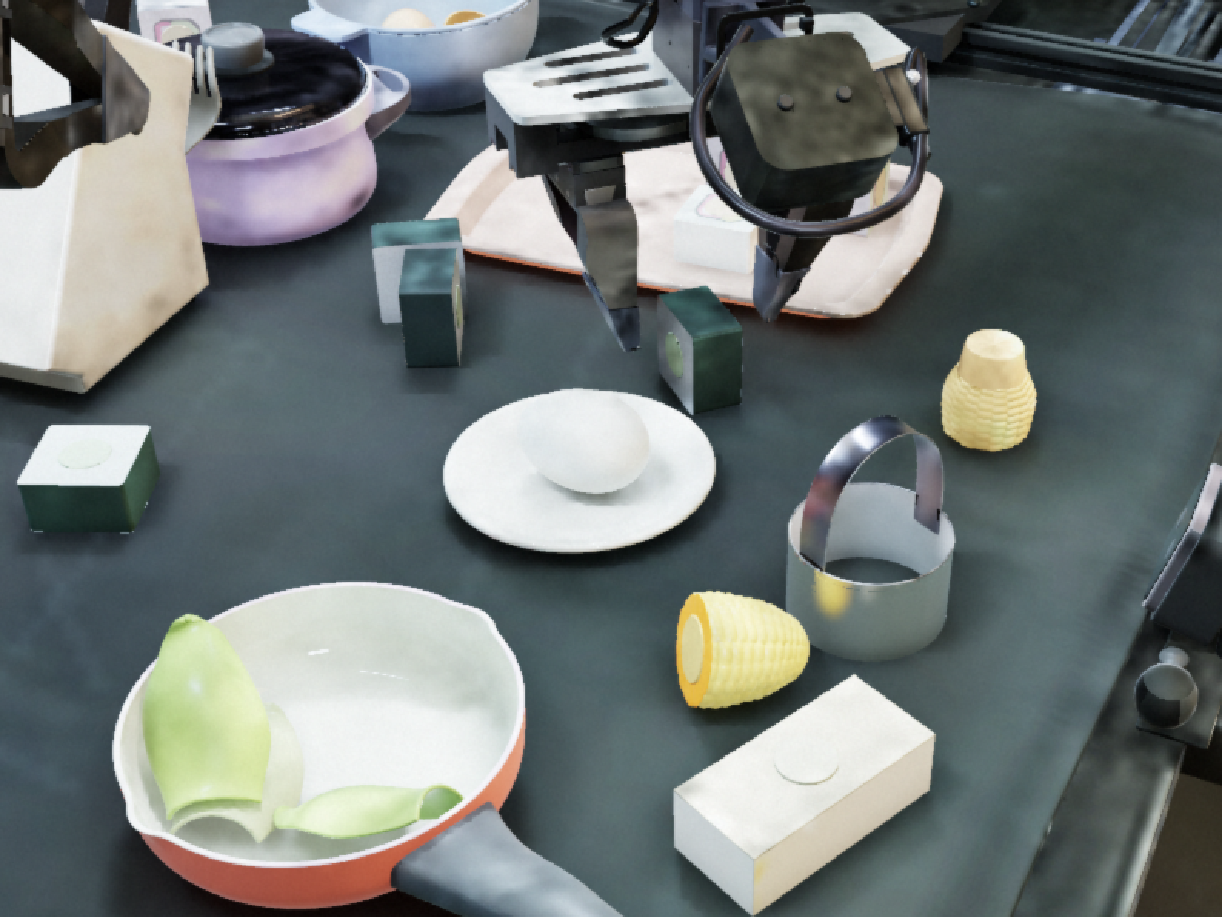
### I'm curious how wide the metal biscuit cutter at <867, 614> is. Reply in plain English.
56 mm

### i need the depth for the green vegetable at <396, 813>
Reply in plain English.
Estimated at 461 mm.

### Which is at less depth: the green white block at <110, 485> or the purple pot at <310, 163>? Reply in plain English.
It looks like the green white block is nearer.

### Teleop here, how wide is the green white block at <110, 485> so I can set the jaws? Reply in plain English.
roughly 49 mm

